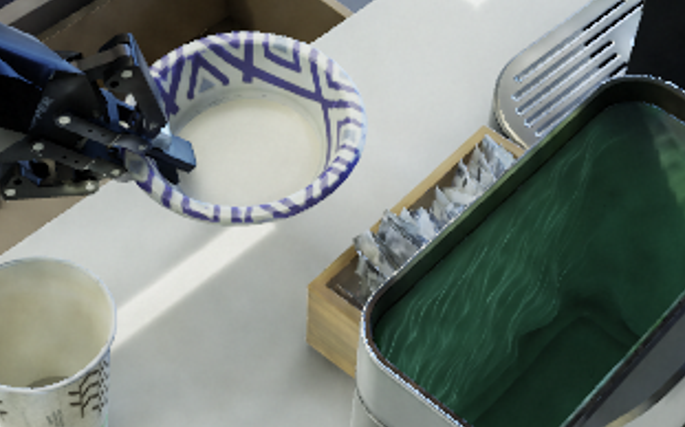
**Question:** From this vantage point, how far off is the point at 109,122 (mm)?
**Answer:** about 837 millimetres

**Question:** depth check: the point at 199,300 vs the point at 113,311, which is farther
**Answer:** the point at 199,300

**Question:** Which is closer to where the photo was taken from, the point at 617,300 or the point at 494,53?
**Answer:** the point at 617,300

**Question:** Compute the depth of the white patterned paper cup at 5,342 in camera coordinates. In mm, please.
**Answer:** about 830 millimetres

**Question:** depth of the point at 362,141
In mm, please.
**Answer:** about 874 millimetres

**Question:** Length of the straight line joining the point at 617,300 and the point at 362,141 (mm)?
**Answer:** about 188 millimetres

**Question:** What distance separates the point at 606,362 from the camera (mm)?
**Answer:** about 887 millimetres

